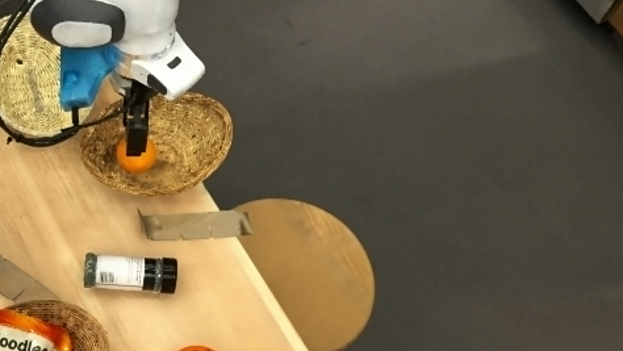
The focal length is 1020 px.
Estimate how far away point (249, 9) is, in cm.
313.4
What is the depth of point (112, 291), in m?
1.401
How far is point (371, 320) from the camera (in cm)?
261.4
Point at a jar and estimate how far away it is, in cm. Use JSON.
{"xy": [109, 270], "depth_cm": 136.6}
